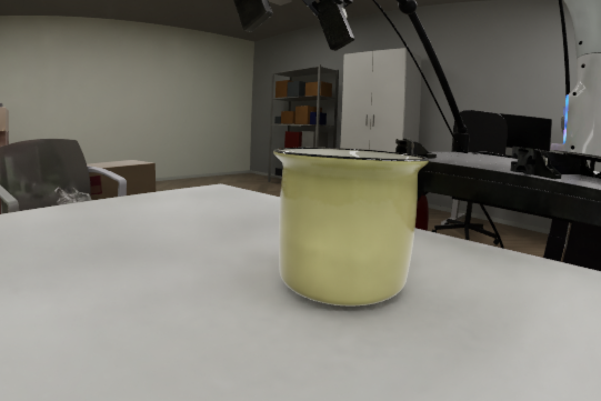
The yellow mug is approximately 8.1 centimeters in width.
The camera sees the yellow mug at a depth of 17.1 centimeters.
